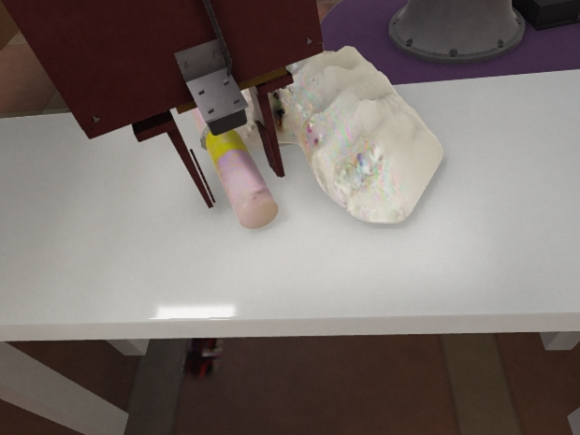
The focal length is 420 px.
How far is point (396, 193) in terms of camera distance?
11.86 inches

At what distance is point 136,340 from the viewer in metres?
0.797

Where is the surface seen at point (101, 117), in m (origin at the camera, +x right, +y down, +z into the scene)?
(-0.112, -0.059, 0.254)

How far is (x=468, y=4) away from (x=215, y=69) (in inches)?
24.53

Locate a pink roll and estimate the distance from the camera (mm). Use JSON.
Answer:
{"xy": [227, 153], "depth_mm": 338}

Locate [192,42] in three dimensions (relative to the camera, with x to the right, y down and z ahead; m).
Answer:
(-0.057, -0.103, 0.249)

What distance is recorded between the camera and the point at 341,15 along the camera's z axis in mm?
919

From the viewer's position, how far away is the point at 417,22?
770mm

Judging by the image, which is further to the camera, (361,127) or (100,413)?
(100,413)

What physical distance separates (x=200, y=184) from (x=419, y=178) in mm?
164

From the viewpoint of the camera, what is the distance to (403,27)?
805 millimetres

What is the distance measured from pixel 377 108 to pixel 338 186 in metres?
0.077

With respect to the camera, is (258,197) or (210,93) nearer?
(210,93)

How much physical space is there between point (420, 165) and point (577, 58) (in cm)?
60.5

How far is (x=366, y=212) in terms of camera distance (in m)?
0.299

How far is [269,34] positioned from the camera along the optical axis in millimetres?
263

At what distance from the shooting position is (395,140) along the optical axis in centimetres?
32.1

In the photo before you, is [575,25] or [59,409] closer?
[59,409]
